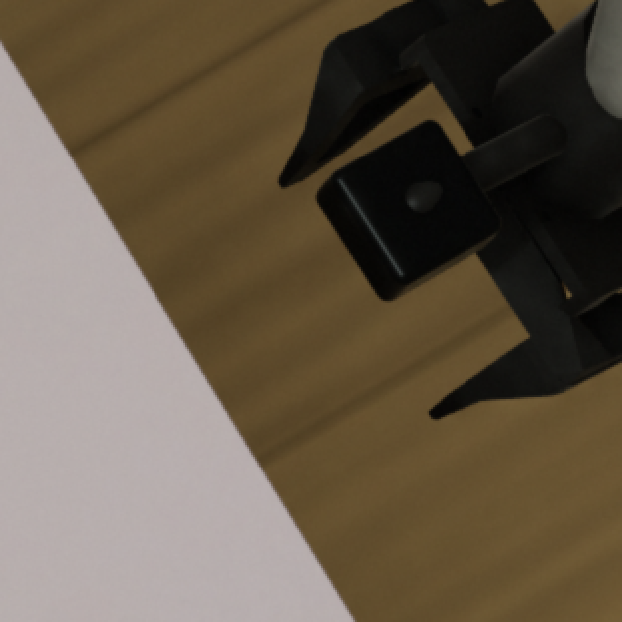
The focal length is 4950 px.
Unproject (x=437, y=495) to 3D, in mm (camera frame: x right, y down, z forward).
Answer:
(55, 81, 2160)

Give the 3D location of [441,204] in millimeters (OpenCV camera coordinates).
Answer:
(40, -33, 1519)

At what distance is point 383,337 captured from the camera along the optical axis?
2169 mm

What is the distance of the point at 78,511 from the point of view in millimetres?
1408

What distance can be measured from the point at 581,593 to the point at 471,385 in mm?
550

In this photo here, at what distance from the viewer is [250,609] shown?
140.5 cm

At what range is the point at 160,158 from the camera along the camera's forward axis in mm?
2178

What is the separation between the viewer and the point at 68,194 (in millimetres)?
1419

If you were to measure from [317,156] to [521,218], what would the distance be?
9.8 cm

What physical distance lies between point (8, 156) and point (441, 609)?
30.23 inches

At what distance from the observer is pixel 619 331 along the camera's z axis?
5.257 feet

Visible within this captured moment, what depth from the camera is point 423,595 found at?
2.15m

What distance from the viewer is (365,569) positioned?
2.16 m

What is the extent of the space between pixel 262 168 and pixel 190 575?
784mm

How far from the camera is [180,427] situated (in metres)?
1.41

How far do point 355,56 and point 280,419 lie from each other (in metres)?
0.58

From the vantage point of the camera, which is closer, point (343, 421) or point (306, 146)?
point (306, 146)

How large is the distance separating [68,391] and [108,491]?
3.1 centimetres

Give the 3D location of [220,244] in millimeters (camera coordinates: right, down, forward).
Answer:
(-40, -29, 2174)
